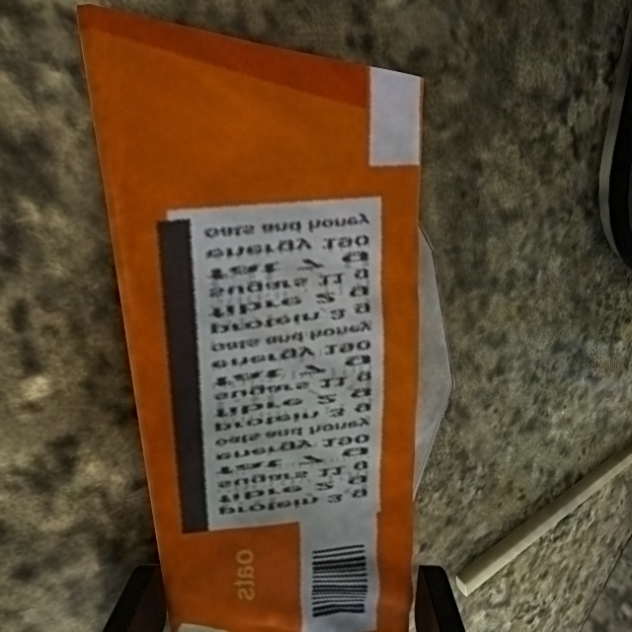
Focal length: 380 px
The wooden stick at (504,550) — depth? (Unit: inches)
7.6
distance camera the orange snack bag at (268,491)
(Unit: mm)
93
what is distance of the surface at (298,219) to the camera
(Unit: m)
0.079
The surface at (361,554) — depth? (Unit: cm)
9.8
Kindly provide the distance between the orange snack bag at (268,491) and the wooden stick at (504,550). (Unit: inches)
6.4
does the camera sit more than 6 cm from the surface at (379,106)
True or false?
True.
